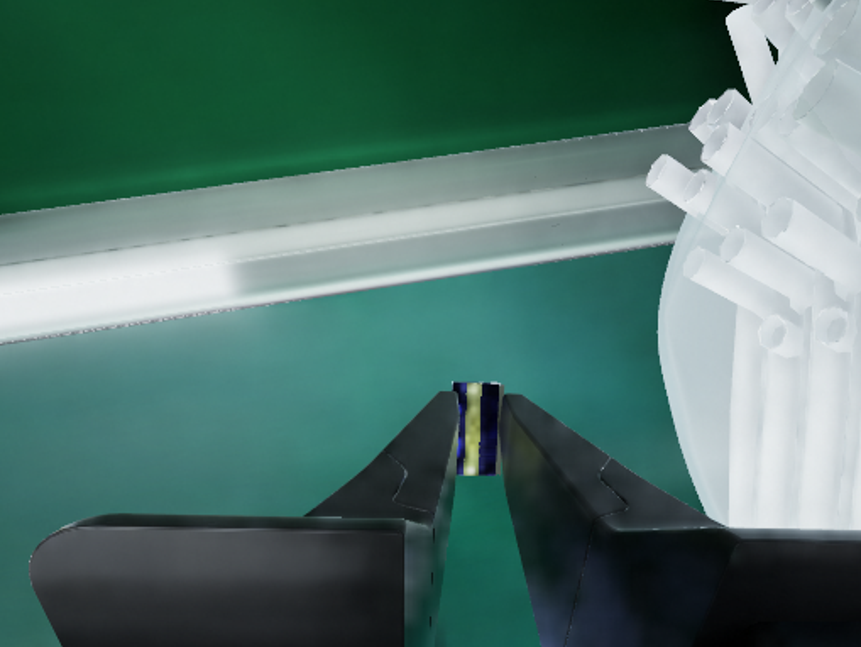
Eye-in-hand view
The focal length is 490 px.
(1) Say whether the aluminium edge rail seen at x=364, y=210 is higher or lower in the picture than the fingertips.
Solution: higher
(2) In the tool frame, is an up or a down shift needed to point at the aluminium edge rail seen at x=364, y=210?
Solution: up
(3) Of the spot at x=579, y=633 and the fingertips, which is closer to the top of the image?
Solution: the fingertips
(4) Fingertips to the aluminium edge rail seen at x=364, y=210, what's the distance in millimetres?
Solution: 115
